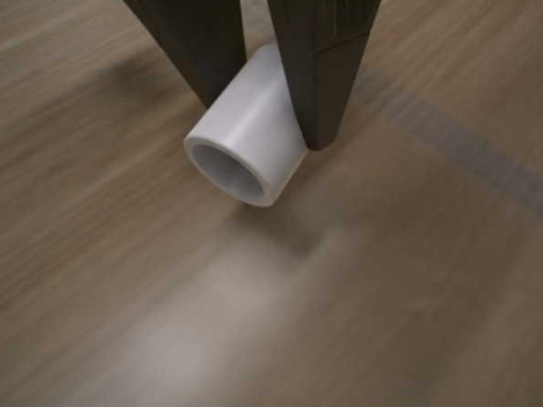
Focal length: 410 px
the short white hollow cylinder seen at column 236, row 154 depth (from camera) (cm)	11.3
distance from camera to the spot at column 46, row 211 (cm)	16.6
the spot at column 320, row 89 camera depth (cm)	10.9
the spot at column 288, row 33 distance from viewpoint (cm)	9.7
